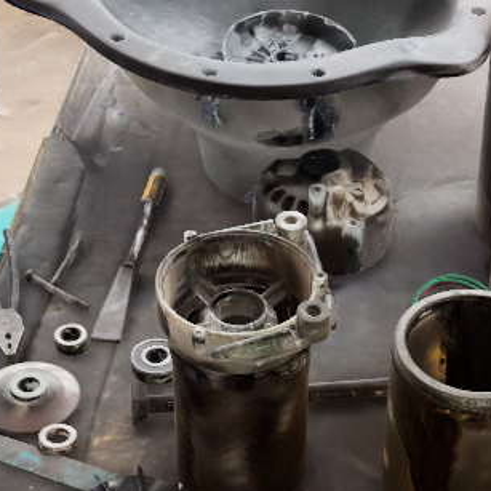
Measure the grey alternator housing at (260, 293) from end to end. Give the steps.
True size ≈ 11.8 cm
Opposite edges: (156, 314), (327, 280)
Size in pixels = √((327 - 156)² + (314 - 280)²) = 174 px
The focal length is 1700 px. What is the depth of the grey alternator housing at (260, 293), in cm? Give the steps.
Depth = focal length · true size / size in pixels = 1700 · 11.8 / 174 = 115.3 cm
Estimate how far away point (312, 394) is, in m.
1.311
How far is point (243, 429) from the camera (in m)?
1.179
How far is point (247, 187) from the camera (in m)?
1.489
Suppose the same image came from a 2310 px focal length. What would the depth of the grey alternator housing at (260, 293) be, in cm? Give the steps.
Depth = focal length · true size / size in pixels = 2310 · 11.8 / 174 = 156.7 cm
